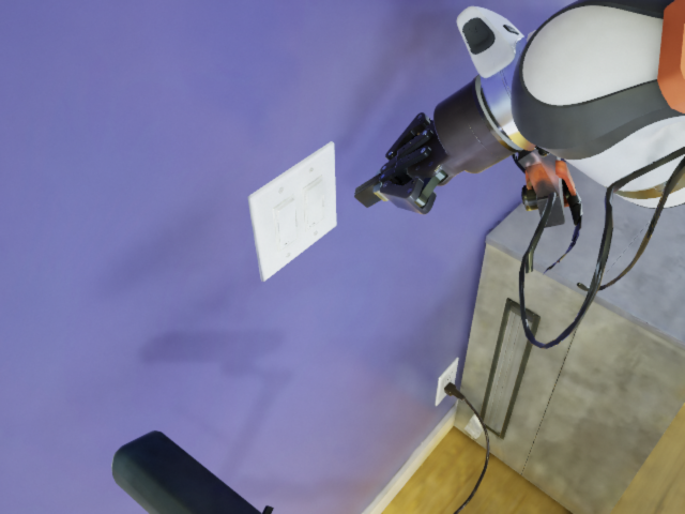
* **real distance the spot at x=72, y=100 to the switch plate seen at x=273, y=193:** 251 mm
* **range to the spot at x=426, y=343:** 1303 mm
* **measured depth of the light switch seen at x=287, y=237:** 709 mm
* **viewer distance to the switch plate seen at x=273, y=193:** 657 mm
* **the spot at x=613, y=496 z-depth:** 1441 mm
* **the spot at x=72, y=100-the spot at x=177, y=103 closer to camera:** the spot at x=72, y=100
